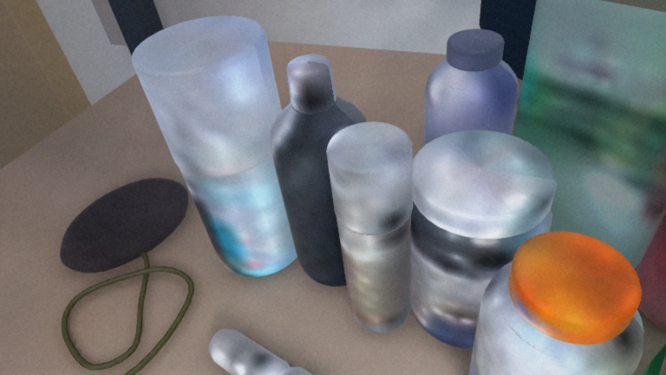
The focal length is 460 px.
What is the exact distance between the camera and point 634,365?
0.162 metres

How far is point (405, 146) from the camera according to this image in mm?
195

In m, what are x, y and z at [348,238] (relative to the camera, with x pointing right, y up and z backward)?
(0.007, -0.024, -0.219)

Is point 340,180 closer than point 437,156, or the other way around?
point 340,180

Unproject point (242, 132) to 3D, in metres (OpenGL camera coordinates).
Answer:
(-0.046, 0.028, -0.234)

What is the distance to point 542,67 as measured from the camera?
0.240 m

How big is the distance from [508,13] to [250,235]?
0.242 meters

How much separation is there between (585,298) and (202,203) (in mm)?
200

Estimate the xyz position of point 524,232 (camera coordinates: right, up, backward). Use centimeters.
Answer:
(8.1, -1.9, -19.4)

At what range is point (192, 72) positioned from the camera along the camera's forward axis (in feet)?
0.680

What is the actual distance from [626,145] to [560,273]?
10.5 centimetres

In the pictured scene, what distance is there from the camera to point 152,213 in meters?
0.337

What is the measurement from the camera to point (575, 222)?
27.5 centimetres

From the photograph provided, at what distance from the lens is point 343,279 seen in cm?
28.7

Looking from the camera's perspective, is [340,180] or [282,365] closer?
[340,180]

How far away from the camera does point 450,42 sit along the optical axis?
27.2 centimetres

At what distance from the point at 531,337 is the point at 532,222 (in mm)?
50

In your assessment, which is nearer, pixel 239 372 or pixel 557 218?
pixel 239 372

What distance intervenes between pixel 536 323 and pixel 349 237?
3.49 inches

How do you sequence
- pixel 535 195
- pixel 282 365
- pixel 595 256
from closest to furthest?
pixel 595 256, pixel 535 195, pixel 282 365

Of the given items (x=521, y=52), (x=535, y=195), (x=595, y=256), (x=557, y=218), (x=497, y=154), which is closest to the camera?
(x=595, y=256)

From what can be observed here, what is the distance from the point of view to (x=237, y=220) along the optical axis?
0.270m

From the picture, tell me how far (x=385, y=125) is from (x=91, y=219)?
243mm
